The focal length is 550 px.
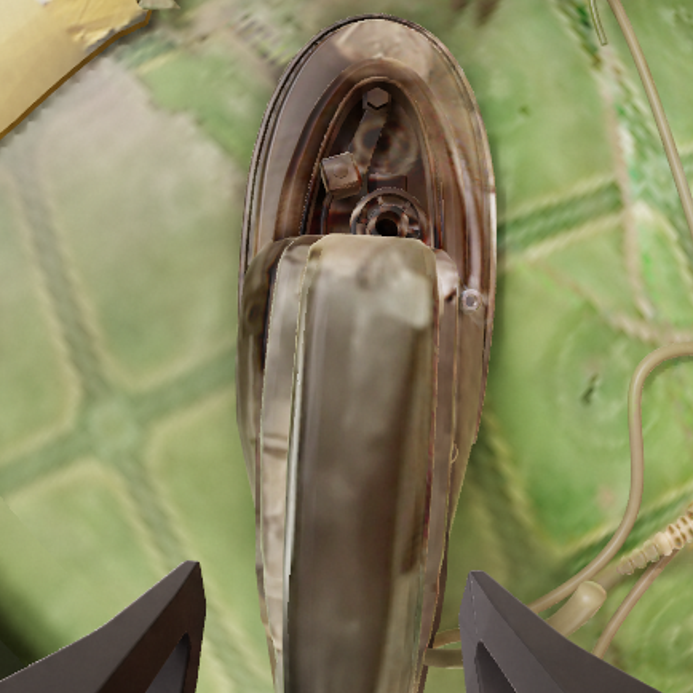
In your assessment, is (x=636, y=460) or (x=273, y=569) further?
(x=636, y=460)

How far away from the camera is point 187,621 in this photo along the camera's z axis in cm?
8.9

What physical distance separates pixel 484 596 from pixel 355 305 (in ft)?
0.193

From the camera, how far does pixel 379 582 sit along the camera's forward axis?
0.099 meters

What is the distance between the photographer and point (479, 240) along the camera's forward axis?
0.698 feet

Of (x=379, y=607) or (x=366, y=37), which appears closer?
(x=379, y=607)

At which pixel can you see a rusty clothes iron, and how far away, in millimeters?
(345, 385), 102 millimeters

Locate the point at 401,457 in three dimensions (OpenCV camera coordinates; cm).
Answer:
(1.0, 2.1, 10.1)

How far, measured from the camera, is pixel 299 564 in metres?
0.100

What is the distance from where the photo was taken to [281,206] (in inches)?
8.07

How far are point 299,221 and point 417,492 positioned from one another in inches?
5.24

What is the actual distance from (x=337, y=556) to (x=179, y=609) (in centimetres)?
3.2

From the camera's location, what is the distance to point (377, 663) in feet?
0.323

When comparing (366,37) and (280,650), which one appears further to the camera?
(366,37)

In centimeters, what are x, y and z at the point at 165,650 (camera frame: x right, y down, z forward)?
(-3.0, 4.8, 7.6)

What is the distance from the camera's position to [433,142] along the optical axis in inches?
8.01

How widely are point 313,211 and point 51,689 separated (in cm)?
18.9

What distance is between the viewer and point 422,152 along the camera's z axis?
0.209m
